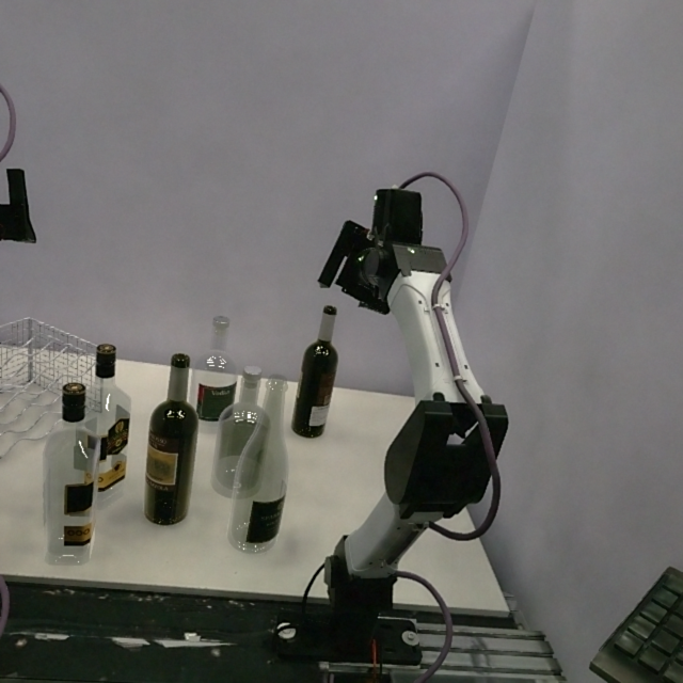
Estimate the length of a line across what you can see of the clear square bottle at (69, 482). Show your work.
Physical size: about 7.3 cm
Edges: (42, 481), (97, 485)
Size in pixels = sqrt((97 - 42)^2 + (485 - 481)^2) = 55 px
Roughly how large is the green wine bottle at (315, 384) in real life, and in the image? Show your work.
Physical size: about 29.1 cm
Edges: (305, 437), (331, 305)
Size in pixels = sqrt((331 - 305)^2 + (437 - 305)^2) = 135 px
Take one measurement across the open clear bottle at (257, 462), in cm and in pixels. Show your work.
Physical size: about 7.7 cm
Edges: (239, 460), (289, 468)
Size in pixels = sqrt((289 - 239)^2 + (468 - 460)^2) = 51 px
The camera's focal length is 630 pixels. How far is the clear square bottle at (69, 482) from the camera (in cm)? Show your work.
Distance = focal length * physical size / size in pixels = 630 * 7.3 / 55 = 83.6 cm
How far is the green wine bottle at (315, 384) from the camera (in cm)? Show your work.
Distance = focal length * physical size / size in pixels = 630 * 29.1 / 135 = 135.8 cm
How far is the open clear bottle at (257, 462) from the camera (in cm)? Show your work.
Distance = focal length * physical size / size in pixels = 630 * 7.7 / 51 = 95.1 cm
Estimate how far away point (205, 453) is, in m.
1.23
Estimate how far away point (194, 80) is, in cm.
129.3
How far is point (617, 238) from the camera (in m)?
0.91
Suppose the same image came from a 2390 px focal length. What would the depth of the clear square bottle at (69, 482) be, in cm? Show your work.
Distance = focal length * physical size / size in pixels = 2390 * 7.3 / 55 = 317.2 cm
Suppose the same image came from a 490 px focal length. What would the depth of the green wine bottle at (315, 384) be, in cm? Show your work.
Distance = focal length * physical size / size in pixels = 490 * 29.1 / 135 = 105.6 cm
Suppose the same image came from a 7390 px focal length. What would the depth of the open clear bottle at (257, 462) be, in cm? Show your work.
Distance = focal length * physical size / size in pixels = 7390 * 7.7 / 51 = 1115.7 cm
